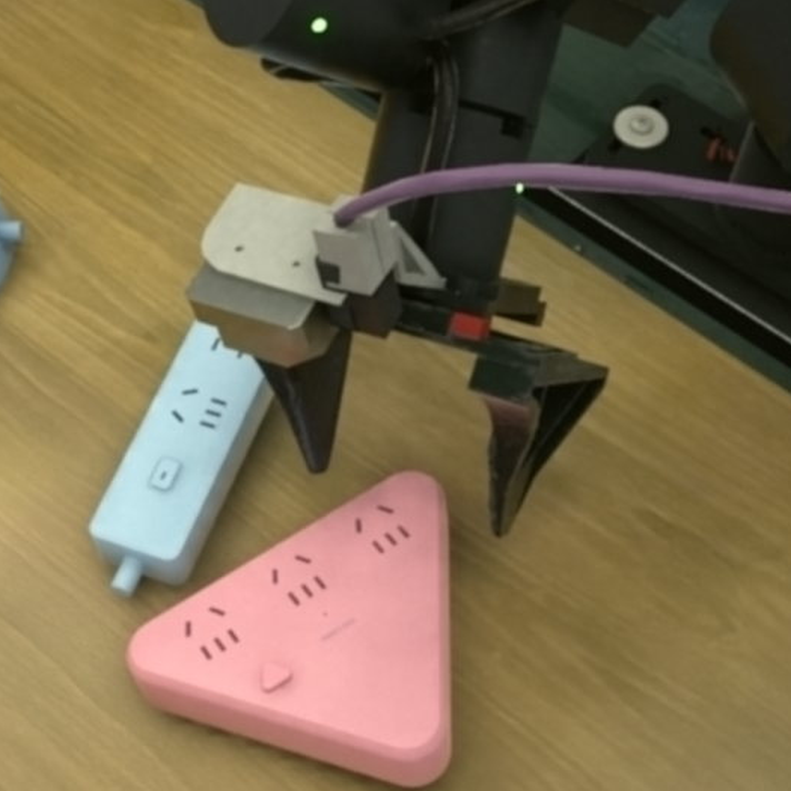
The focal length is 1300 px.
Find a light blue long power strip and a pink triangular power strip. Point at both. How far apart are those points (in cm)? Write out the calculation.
Light blue long power strip: pixel (178, 487), depth ≈ 56.3 cm
Pink triangular power strip: pixel (232, 660), depth ≈ 51.6 cm
Difference in the image plane ≈ 7.5 cm
Depth difference = 56.3 − 51.6 = 4.7 cm
Straight-line distance = √(difference in the image plane² + depth difference²) = √(7.5² + 4.7²) = 8.9 cm
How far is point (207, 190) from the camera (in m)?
0.68
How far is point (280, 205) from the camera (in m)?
0.41
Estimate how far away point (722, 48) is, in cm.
55.1
